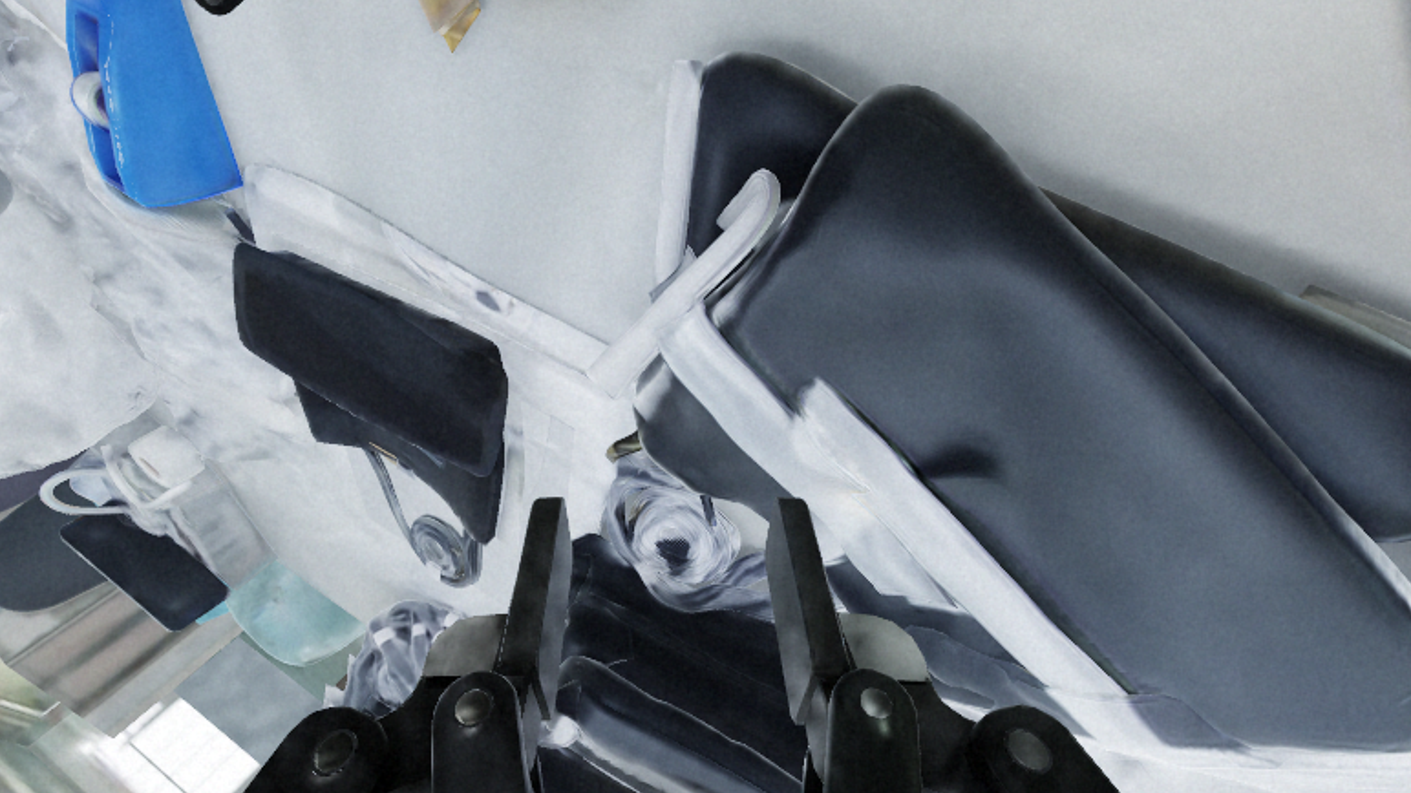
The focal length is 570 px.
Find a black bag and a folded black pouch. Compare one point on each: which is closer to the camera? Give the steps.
Black bag: pixel (1073, 412), depth ~ 22.9 cm
Folded black pouch: pixel (417, 401), depth ~ 52.3 cm
Compare the depths: 22.9 < 52.3
Closer to the camera: black bag
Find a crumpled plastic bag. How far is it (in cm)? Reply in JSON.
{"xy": [227, 433], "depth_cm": 91.4}
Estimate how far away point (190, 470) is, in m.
0.893
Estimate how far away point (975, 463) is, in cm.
26.6
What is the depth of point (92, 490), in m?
1.305
